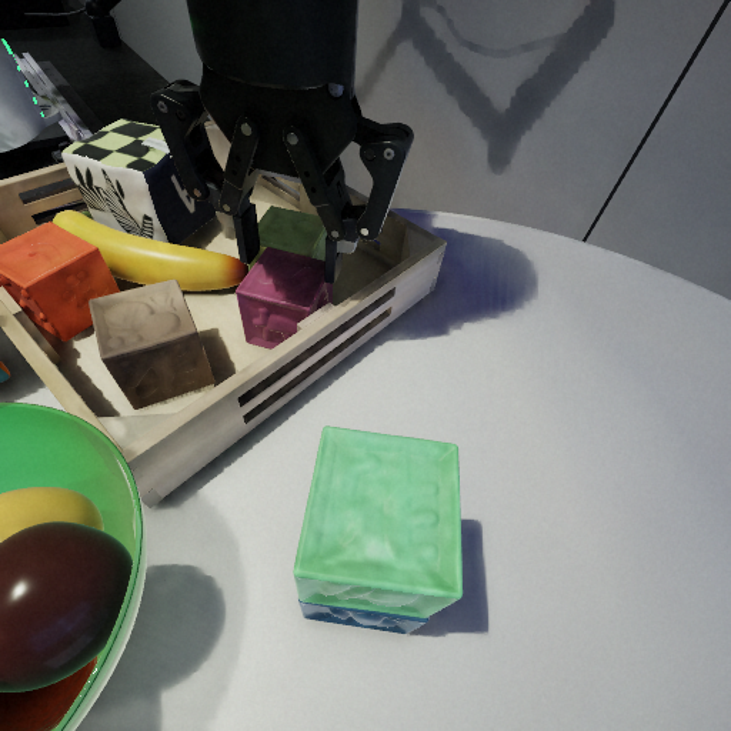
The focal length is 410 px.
the brown block at column 134, row 331 z distance from camera ... 24.8 centimetres
the spot at column 374, row 156 observed depth ... 21.1 centimetres
sensor-to-blue cube at column 390, row 624 distance ... 19.6 centimetres
the spot at column 598, row 503 depth ... 26.2 centimetres
estimated 3D distance, the spot at column 339, row 459 to the brown block at column 134, row 331 ... 17.0 centimetres
